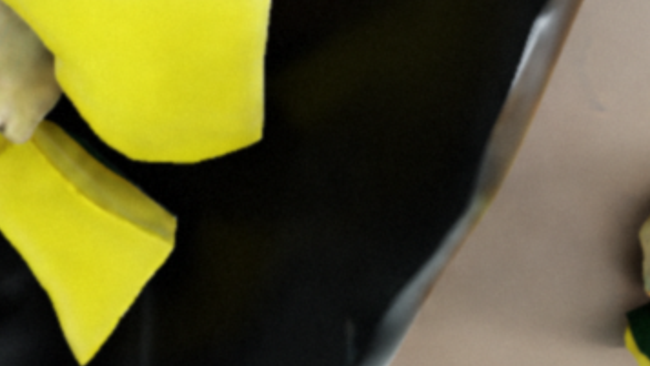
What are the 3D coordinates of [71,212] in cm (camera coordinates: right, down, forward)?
(-7.1, 0.8, 22.5)

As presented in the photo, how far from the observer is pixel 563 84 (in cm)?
30.5

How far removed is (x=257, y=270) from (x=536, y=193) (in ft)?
0.443

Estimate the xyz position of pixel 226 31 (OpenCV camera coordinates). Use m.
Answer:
(-0.021, -0.032, 0.175)

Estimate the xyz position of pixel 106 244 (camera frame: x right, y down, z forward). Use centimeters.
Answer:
(-6.3, 1.8, 23.1)

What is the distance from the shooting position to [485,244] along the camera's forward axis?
1.128 feet

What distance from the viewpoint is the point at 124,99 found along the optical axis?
0.192 meters

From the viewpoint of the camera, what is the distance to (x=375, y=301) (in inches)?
8.31

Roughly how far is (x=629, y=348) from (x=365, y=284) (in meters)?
0.211

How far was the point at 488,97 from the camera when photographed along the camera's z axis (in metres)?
0.173

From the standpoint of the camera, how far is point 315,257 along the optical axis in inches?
8.91

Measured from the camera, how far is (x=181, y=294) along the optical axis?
26.3 cm

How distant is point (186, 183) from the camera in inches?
10.15

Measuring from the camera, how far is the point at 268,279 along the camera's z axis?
0.239 m

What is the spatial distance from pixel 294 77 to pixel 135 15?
6.3 cm

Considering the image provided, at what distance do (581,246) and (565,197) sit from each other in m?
0.027
